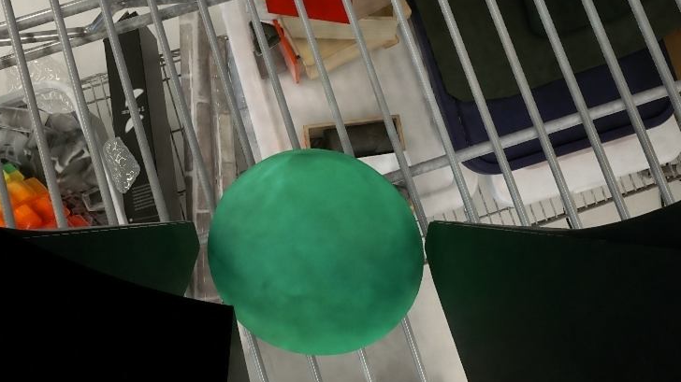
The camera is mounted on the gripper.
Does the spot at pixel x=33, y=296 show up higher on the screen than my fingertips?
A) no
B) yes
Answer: A)
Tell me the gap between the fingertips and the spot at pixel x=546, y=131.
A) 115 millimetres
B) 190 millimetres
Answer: A)
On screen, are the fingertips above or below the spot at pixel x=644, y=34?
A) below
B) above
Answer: A)
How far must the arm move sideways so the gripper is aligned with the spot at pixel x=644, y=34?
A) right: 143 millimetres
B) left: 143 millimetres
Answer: A)
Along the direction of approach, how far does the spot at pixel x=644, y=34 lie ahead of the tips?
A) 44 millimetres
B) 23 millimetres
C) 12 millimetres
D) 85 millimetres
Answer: D)
